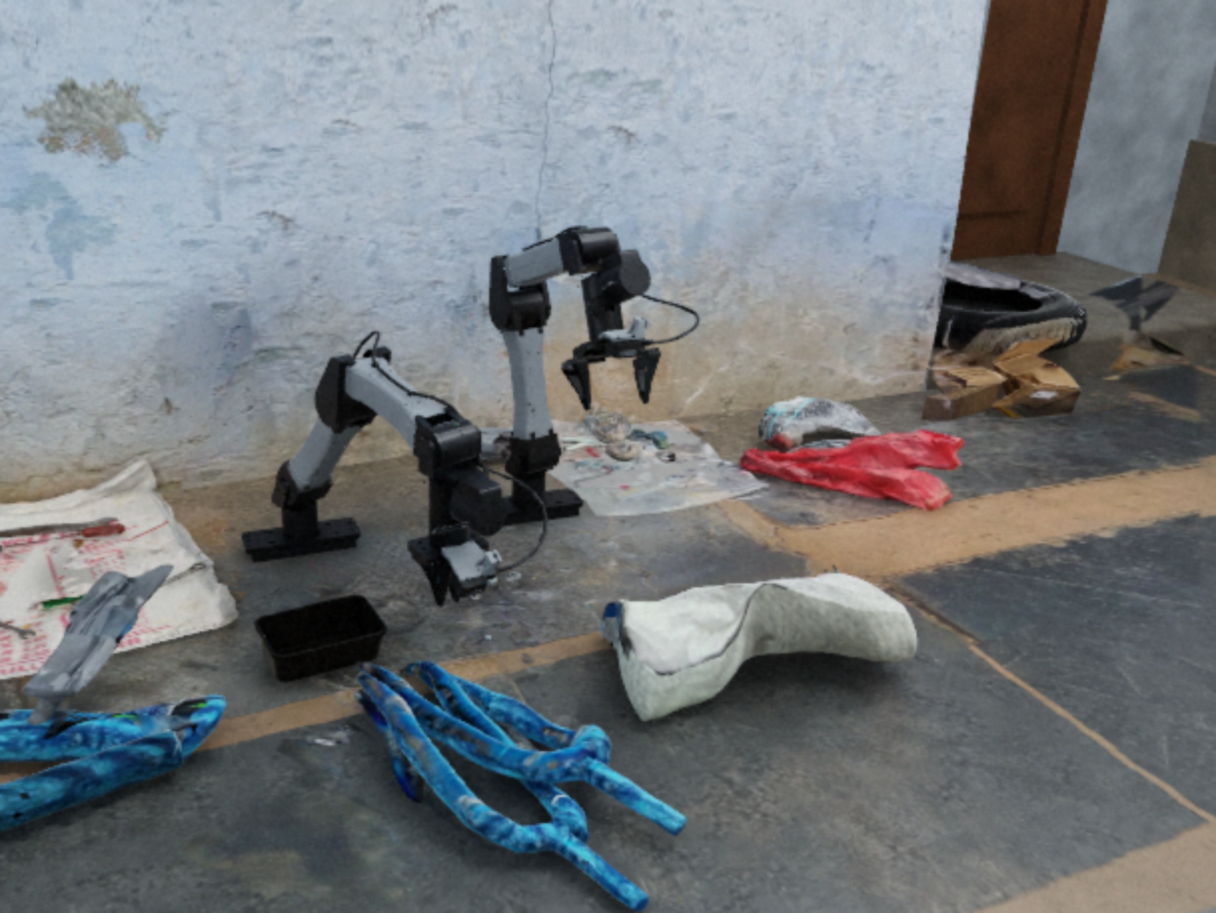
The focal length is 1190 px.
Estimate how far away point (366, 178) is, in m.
2.202
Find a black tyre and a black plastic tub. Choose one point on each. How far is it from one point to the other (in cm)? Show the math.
Black tyre: pixel (999, 318), depth: about 297.8 cm
Black plastic tub: pixel (346, 630), depth: about 180.4 cm
Difference in the image plane: about 158.7 cm
Depth difference = 297.8 - 180.4 = 117.4 cm
Total distance = sqrt(difference in the image plane^2 + depth difference^2) = sqrt(158.7^2 + 117.4^2) = 197.4 cm
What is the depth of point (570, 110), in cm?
231.8
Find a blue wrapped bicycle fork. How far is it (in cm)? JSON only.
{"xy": [572, 760], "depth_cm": 144.8}
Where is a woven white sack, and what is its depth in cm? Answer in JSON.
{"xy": [685, 644], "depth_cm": 163.0}
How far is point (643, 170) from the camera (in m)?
2.434
